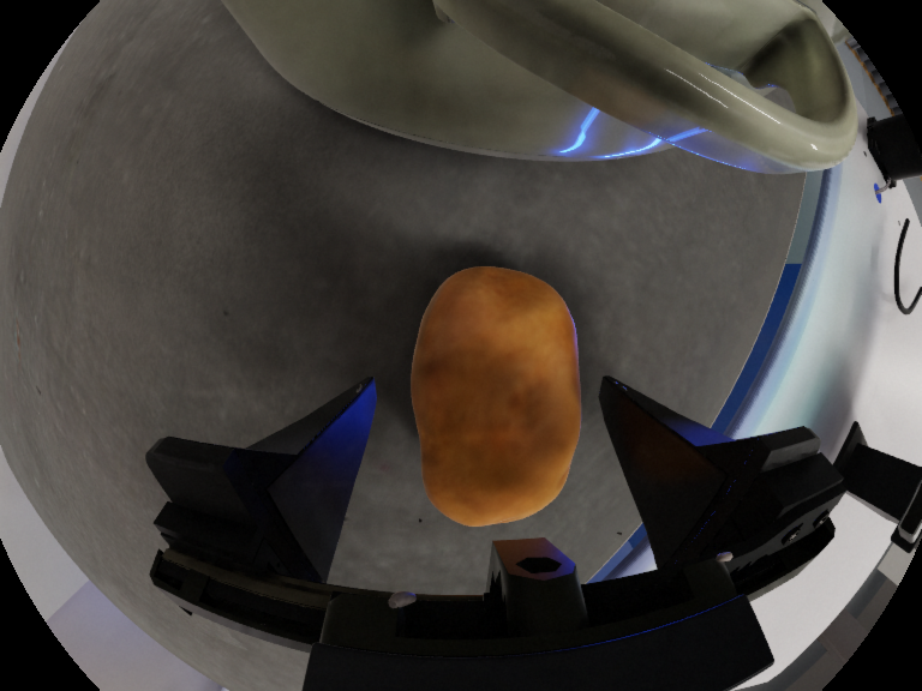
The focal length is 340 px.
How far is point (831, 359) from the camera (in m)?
0.143
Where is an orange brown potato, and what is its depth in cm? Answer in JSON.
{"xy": [491, 449], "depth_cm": 9.1}
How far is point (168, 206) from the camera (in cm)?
13.2
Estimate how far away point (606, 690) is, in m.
0.020
